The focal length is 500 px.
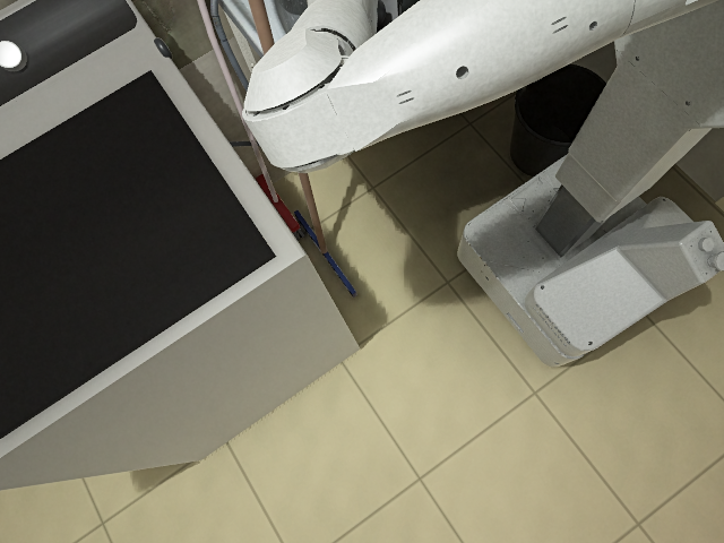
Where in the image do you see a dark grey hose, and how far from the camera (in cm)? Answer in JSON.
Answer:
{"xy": [216, 20], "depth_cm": 99.9}

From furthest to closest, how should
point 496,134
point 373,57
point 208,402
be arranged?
1. point 496,134
2. point 208,402
3. point 373,57

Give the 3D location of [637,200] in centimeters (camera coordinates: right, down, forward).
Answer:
(82.4, -21.2, 148.3)

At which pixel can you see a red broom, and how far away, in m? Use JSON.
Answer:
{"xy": [282, 207], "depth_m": 1.715}

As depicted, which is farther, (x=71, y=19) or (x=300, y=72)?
(x=71, y=19)

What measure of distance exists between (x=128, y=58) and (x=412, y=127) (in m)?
0.67

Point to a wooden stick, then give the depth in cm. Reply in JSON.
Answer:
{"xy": [321, 244], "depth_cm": 164.7}

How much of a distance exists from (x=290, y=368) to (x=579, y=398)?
3.026ft

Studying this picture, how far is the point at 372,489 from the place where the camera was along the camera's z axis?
1.52 meters

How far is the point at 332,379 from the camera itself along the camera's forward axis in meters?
1.64

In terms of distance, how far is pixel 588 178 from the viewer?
1.08 m

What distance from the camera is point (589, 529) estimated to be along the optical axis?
1.44 metres

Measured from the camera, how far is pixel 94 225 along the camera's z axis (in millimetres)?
784

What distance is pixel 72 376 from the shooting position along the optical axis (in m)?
0.72

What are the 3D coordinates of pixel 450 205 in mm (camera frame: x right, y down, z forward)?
(320, -239, 1789)

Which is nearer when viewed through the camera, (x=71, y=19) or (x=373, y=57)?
(x=373, y=57)

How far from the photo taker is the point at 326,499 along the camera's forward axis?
152.7 cm

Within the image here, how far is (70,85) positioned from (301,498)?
126.6 centimetres

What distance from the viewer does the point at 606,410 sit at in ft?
5.04

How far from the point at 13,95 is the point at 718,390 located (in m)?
1.95
